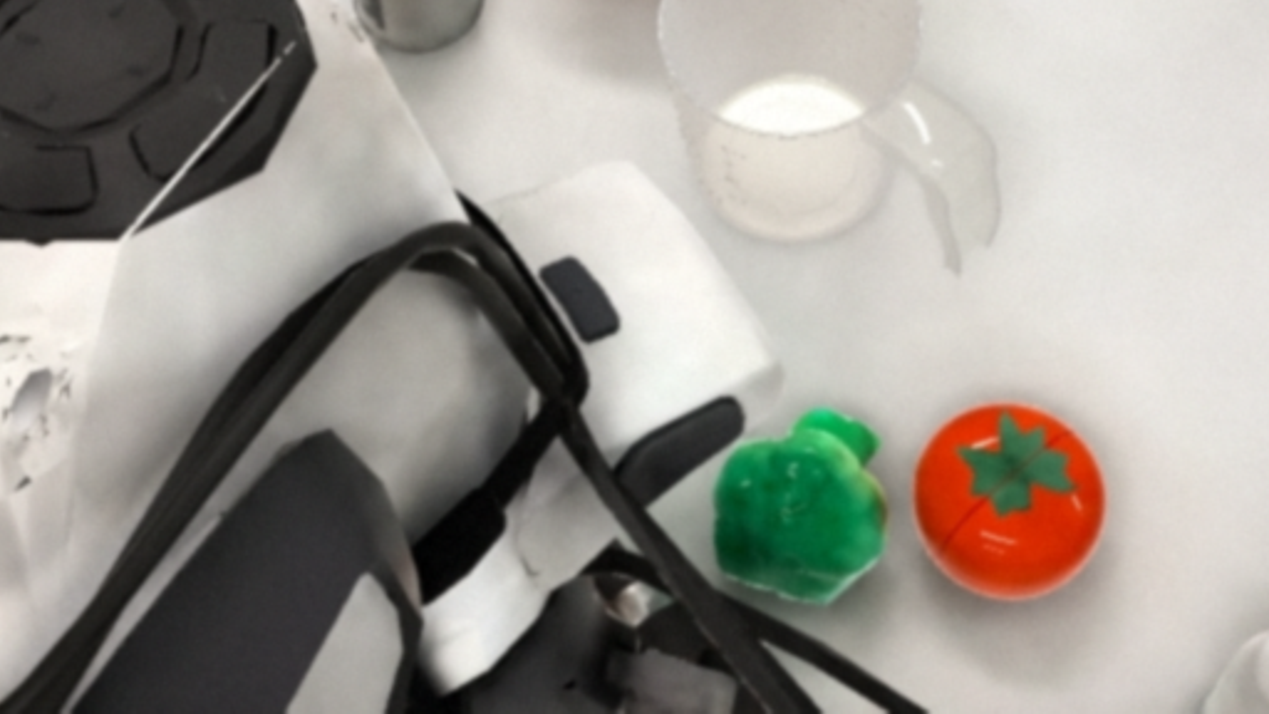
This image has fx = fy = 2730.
1. how wide the green broccoli toy is, in centimeters?
approx. 5.2 centimetres
2. Judging by the image, how wide do you think the red tomato at x=1034, y=474 is, in centimeters?
approx. 5.7 centimetres
3. what depth is the red tomato at x=1034, y=474 at
Use centimeters.
approx. 81.2 centimetres
4. Tell me the distance from the viewpoint to the green broccoli toy. Use centimeters.
approx. 81.0 centimetres
5. Please tell me the depth of the clear measuring cup as seen from the camera. Use centimeters.
approx. 93.1 centimetres
